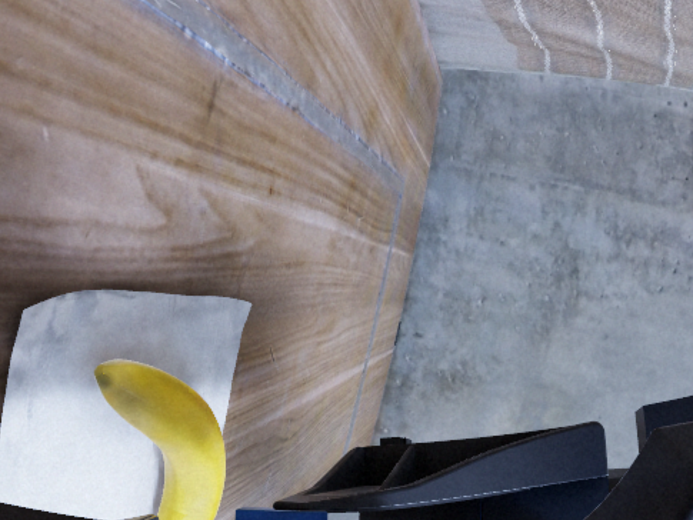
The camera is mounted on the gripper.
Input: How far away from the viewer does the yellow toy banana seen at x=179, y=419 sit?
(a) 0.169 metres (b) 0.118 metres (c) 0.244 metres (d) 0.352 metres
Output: c
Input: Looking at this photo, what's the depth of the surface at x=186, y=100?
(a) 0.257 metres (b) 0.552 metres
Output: a
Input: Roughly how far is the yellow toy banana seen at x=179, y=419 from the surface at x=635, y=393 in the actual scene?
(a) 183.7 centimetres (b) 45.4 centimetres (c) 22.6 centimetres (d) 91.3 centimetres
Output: d
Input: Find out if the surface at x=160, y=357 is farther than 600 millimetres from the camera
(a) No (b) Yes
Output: a
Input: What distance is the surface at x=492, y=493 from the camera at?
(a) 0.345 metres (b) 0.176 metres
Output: b
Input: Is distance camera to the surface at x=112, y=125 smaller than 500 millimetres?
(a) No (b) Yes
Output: b
